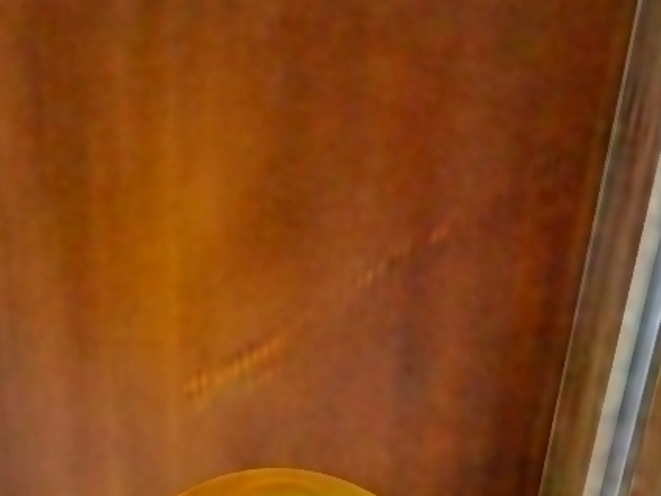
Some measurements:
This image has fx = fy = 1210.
### Roughly how far is the spot at pixel [31, 0] from the spot at pixel [295, 429] in the actual scene?
About 66 mm

### I'd like to know the distance between the spot at pixel [166, 423] and the spot at pixel [323, 456].
About 22 mm

### How far off is the spot at pixel [479, 205] from the spot at pixel [526, 56]?
About 19 mm

### 400 mm — is the spot at pixel [323, 456] closer than that to the camera? Answer yes or no.
Yes

### does the spot at pixel [31, 0] exceed 180 mm in distance from the camera
Answer yes or no.
No

